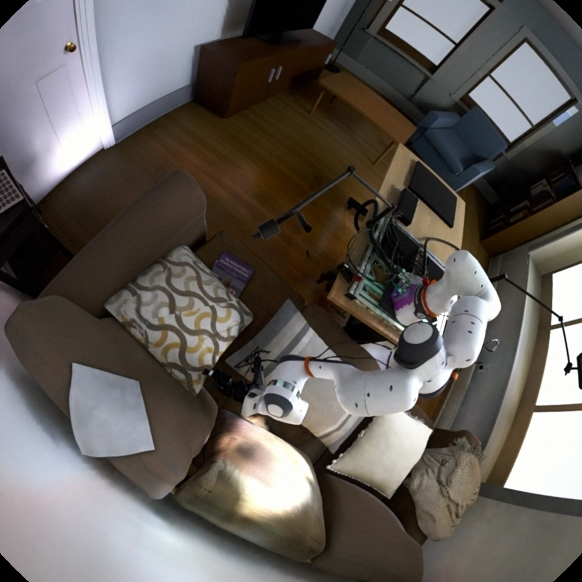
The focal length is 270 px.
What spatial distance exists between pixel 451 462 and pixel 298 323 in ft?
3.675

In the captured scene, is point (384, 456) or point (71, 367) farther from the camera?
point (384, 456)

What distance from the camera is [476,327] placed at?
53.5 centimetres

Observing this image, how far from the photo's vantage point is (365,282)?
0.995 m

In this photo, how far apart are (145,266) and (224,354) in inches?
18.26

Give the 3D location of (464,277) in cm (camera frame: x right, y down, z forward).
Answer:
(49.4, -3.8, 65.9)

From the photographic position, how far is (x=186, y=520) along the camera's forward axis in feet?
2.098

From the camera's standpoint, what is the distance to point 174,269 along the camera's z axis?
0.967 m

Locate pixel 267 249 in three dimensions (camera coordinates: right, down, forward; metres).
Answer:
(-0.151, -0.271, 1.755)

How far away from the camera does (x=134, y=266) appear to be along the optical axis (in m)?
0.838

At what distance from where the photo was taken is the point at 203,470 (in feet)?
2.075

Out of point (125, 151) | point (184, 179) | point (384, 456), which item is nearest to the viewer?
point (184, 179)

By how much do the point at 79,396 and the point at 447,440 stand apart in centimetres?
166.6

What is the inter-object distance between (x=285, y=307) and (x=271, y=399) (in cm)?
44.3

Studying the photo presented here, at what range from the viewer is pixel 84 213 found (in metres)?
1.391

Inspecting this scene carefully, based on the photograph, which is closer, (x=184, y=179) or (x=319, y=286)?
(x=184, y=179)

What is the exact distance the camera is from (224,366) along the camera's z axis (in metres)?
1.032
